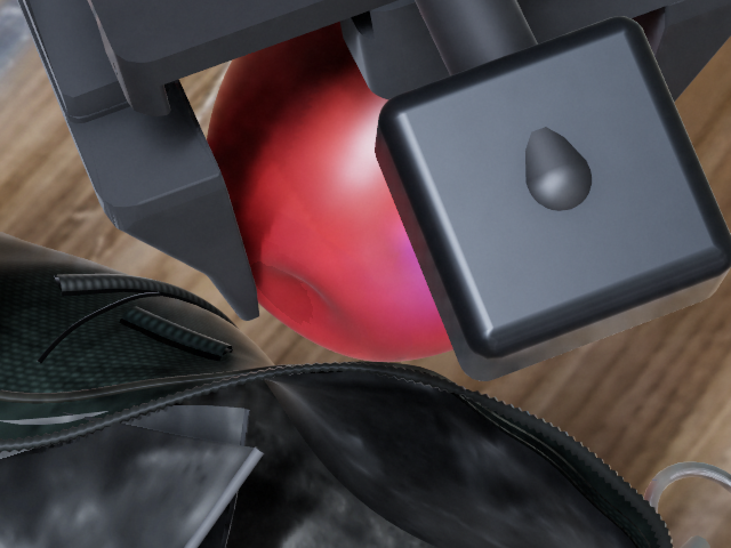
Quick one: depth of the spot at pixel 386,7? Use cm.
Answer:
47.8 centimeters.
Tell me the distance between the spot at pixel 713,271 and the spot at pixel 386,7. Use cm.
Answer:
8.0 centimeters.
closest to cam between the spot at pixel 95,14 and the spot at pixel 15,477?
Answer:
The spot at pixel 95,14.
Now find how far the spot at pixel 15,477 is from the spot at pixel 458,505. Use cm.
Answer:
9.5 centimeters.
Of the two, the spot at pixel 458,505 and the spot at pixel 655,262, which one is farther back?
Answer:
The spot at pixel 458,505.
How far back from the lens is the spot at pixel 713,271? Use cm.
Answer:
42.9 centimeters.
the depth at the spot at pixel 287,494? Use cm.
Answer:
67.5 centimeters.
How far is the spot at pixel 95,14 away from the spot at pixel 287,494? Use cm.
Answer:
21.6 centimeters.
